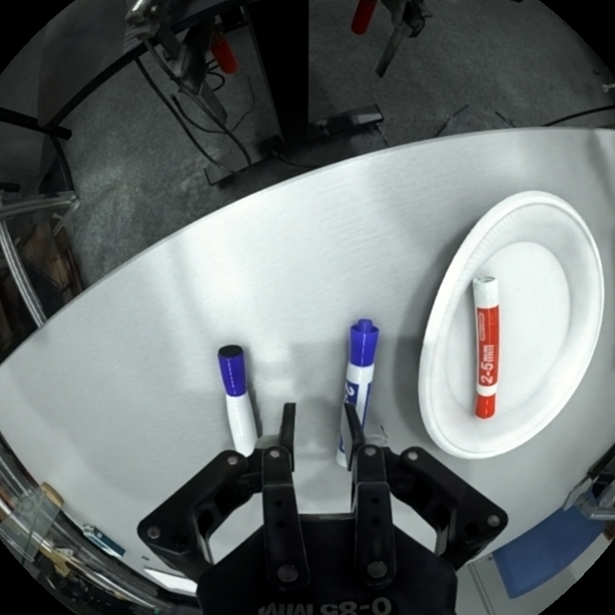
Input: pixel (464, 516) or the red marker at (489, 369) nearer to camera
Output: Pixel (464, 516).
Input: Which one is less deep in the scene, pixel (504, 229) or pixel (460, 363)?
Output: Pixel (504, 229).
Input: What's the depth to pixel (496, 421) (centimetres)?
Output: About 18.5cm.
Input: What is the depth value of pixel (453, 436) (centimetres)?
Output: About 16.6cm.
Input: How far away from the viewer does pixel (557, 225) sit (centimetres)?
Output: About 13.2cm.
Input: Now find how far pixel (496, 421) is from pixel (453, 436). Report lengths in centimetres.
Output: About 6.4cm.
